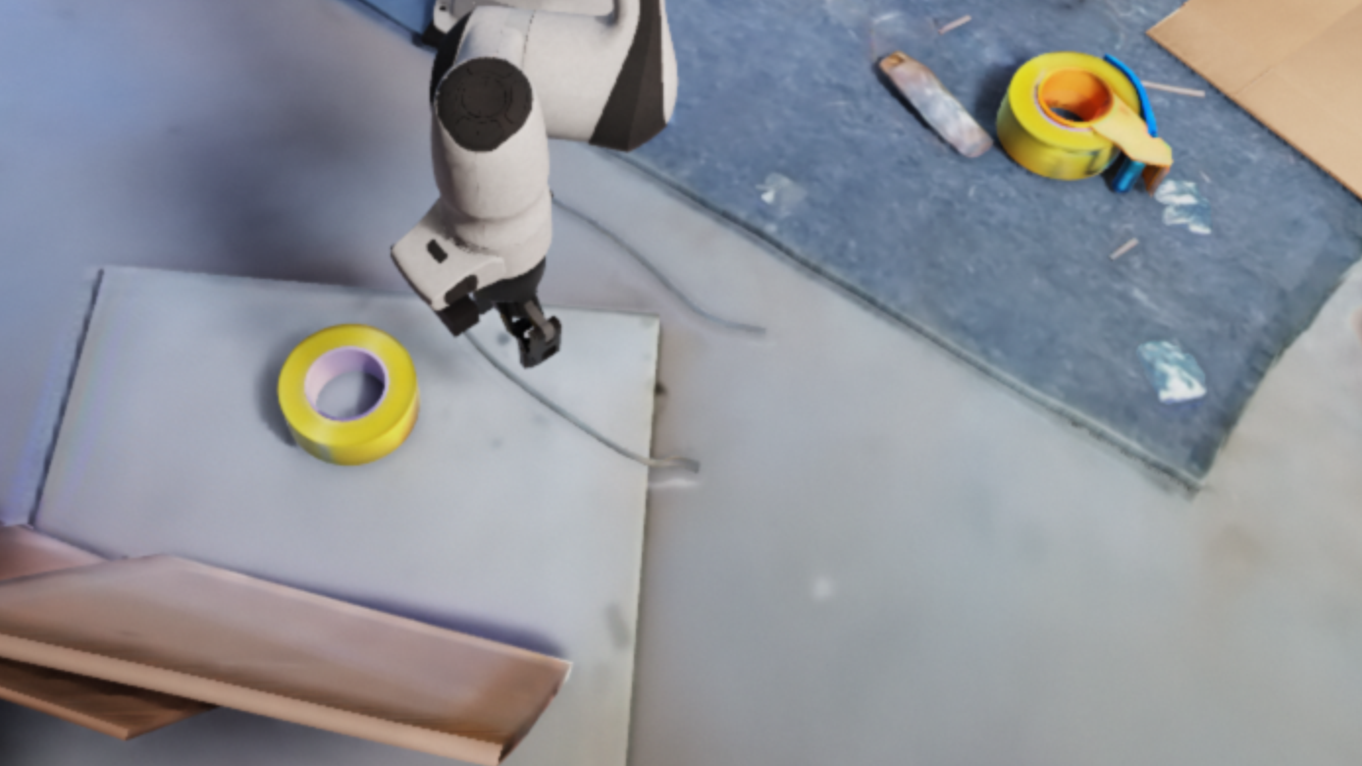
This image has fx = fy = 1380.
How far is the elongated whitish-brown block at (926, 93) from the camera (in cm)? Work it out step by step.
Physical size ~ 15.3 cm
Edges: (891, 55), (981, 153)
Size in pixels = sqrt((981 - 891)**2 + (153 - 55)**2) = 133 px
Depth = focal length * physical size / size in pixels = 1380 * 15.3 / 133 = 158.8 cm
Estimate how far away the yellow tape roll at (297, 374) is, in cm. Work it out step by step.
Physical size ~ 14.2 cm
Edges: (327, 328), (372, 461)
Size in pixels = sqrt((372 - 327)**2 + (461 - 328)**2) = 140 px
Depth = focal length * physical size / size in pixels = 1380 * 14.2 / 140 = 140.0 cm
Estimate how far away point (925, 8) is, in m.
1.588
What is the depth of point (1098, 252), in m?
1.431
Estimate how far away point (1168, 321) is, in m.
1.396
